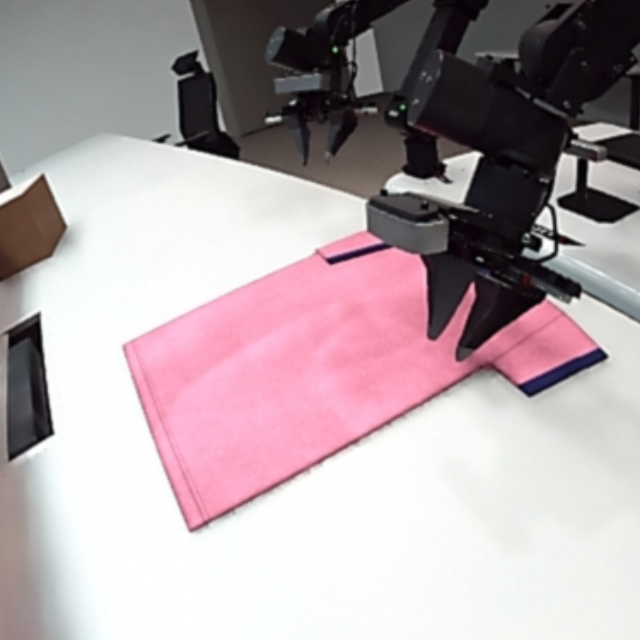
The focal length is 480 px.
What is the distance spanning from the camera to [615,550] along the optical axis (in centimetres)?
24.4

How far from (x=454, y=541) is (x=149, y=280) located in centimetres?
58.8

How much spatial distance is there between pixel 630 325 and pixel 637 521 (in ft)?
0.777

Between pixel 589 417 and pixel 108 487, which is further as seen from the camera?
pixel 108 487

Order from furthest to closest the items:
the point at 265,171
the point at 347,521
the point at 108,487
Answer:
the point at 265,171, the point at 108,487, the point at 347,521

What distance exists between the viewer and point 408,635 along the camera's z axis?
0.232m

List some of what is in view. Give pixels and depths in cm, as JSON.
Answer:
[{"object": "carton", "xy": [26, 219], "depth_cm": 89.3}]

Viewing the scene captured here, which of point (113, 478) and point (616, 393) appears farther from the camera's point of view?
point (113, 478)

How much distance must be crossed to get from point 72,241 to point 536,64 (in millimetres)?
1023

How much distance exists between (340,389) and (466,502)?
15.4cm

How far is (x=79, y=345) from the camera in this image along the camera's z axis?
0.590m

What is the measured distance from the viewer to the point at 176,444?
1.293 ft

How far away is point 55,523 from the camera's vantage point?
0.347m

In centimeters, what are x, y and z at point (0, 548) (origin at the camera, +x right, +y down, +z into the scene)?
(-29.6, 19.6, 32.9)

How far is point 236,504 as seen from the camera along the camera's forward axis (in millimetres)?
331

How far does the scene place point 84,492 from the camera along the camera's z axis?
1.219ft

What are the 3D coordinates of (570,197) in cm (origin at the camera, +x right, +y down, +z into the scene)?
(39.7, -21.1, 67.8)

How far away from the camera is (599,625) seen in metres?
0.207
